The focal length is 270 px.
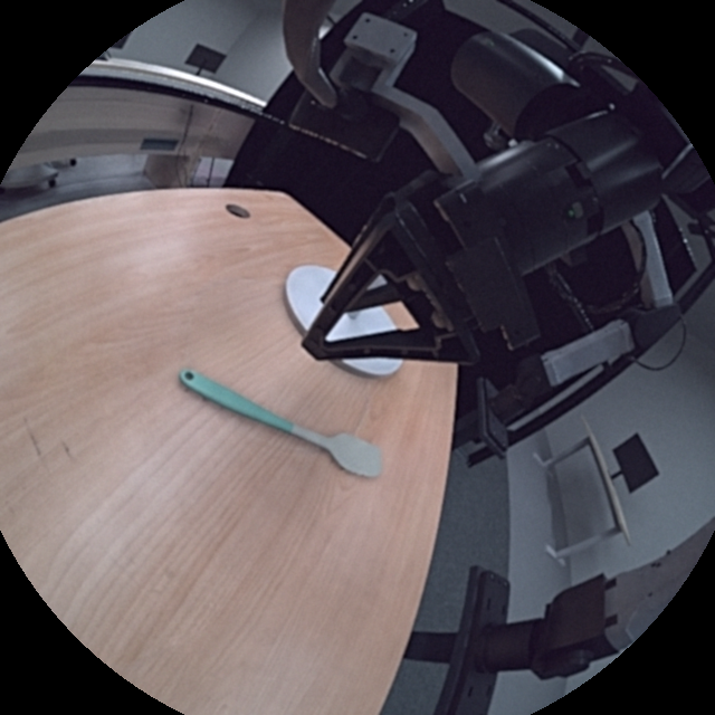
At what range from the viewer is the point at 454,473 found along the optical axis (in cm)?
139.5

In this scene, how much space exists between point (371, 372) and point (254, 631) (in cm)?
29.2

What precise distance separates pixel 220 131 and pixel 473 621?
1926 mm

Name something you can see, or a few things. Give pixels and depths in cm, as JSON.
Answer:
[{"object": "teal spatula", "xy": [364, 458], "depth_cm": 25.4}]

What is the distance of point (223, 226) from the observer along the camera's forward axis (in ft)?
1.130

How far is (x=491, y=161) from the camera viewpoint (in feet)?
0.279

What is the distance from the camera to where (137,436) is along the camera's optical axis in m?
0.137

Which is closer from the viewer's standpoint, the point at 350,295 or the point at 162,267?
the point at 350,295

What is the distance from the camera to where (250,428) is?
20.3 centimetres

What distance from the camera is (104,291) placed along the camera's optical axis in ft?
0.549

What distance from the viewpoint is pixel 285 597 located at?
5.15 inches

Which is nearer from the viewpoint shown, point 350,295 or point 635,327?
point 350,295

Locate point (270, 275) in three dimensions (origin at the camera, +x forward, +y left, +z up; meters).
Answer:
(0.346, 0.117, 0.111)

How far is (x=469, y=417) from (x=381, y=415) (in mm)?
339

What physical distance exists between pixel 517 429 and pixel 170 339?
1.627 m

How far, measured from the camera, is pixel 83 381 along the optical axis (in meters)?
0.124

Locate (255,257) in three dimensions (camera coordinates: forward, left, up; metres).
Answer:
(0.347, 0.143, 0.140)

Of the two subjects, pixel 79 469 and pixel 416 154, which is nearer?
pixel 79 469
